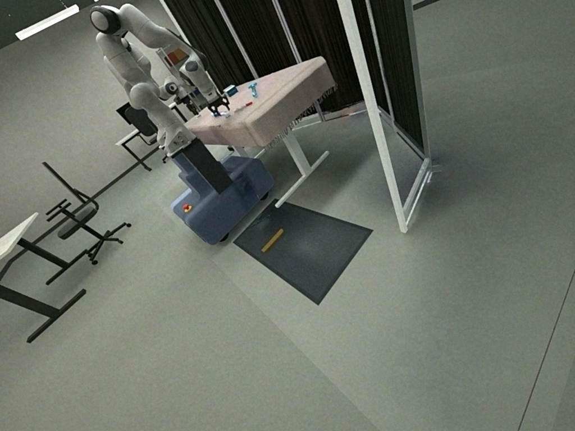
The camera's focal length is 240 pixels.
viewer distance to the spot at pixel x=169, y=85: 6.2 feet
viewer distance to the spot at pixel x=172, y=93: 6.3 feet
viewer distance to the spot at pixel x=106, y=16: 3.5 feet
